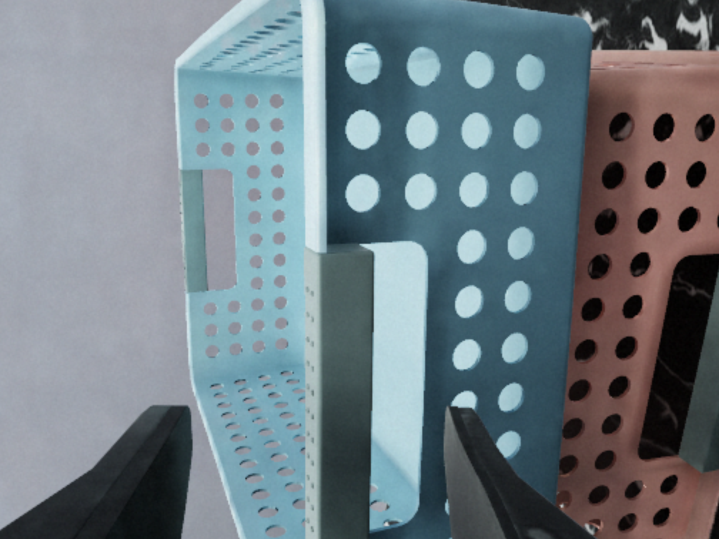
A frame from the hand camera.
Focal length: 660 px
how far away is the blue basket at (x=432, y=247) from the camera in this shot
6.5 inches
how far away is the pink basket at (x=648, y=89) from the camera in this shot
7.8 inches
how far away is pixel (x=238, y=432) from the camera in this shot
14.2 inches
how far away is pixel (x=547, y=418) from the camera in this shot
7.7 inches
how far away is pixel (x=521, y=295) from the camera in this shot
8.4 inches
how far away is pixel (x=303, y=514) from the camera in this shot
11.2 inches
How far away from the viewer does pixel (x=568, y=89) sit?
6.9 inches
